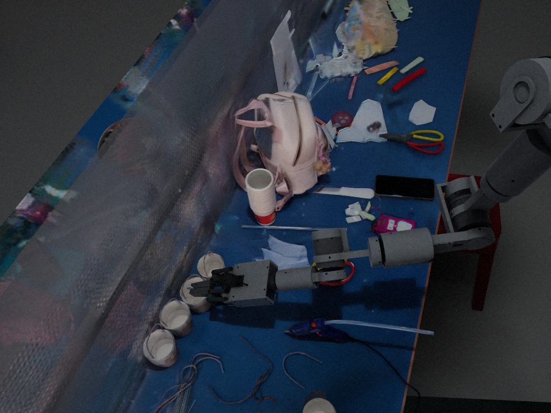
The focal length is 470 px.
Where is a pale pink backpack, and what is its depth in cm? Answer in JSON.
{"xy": [290, 137], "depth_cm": 121.4}
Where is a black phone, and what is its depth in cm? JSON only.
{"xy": [414, 188], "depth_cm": 133.4}
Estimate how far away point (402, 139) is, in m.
1.46
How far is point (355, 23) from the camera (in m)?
1.80
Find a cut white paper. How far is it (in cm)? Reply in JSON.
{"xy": [372, 121], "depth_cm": 152.3}
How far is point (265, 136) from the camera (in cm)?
129.2
